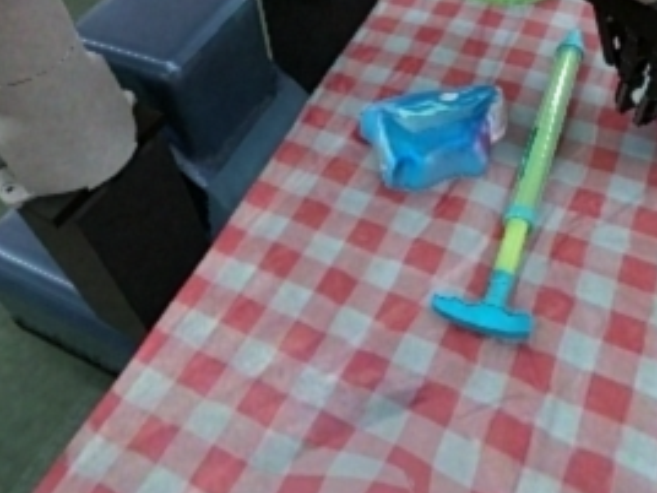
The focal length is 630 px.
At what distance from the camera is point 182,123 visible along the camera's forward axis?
2.645ft

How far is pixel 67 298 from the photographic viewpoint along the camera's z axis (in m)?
1.028

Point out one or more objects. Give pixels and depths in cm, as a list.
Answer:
- water pump [491, 312]: 53.5 cm
- blue pack [425, 155]: 61.4 cm

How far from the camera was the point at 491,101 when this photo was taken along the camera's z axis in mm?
624

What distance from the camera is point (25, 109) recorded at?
22.85 inches

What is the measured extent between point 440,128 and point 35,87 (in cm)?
38.5

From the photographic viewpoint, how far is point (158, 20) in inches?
31.06

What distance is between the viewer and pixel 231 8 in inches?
31.57

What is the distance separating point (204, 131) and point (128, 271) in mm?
206

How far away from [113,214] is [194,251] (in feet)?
0.614

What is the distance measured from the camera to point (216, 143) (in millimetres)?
869

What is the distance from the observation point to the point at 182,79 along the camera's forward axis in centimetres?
75.3

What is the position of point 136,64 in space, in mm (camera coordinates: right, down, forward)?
(-237, -228, 756)

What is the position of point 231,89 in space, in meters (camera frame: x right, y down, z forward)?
(-0.134, -0.222, 0.852)
